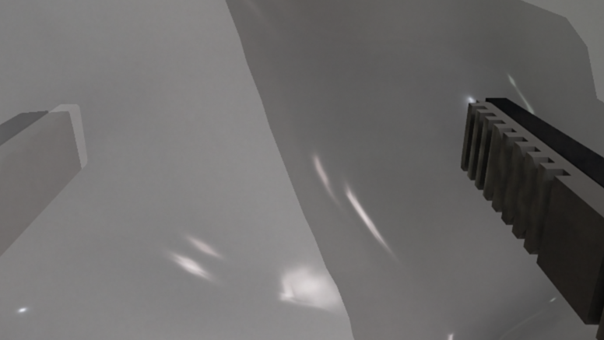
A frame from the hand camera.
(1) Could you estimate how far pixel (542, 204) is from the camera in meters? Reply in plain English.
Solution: The camera is 0.068 metres from pixel (542, 204).
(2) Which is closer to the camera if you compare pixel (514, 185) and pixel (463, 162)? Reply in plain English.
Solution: Pixel (514, 185), it seems.
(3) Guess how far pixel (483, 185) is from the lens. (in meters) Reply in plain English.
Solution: The camera is 0.089 metres from pixel (483, 185).
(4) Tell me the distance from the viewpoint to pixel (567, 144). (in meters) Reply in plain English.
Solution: I'd estimate 0.074 metres.
